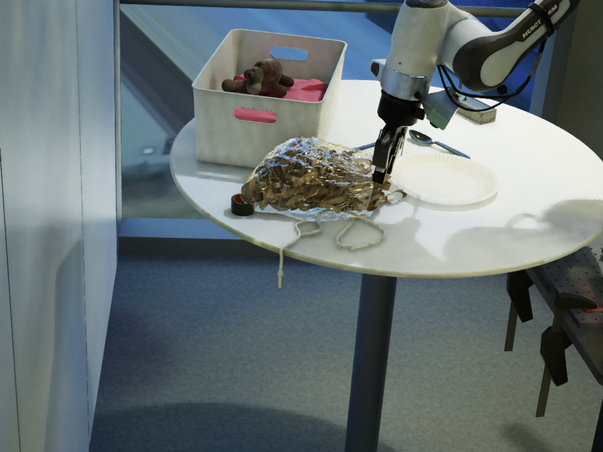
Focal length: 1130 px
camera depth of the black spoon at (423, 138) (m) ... 2.44
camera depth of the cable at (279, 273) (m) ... 2.00
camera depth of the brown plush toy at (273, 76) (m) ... 2.38
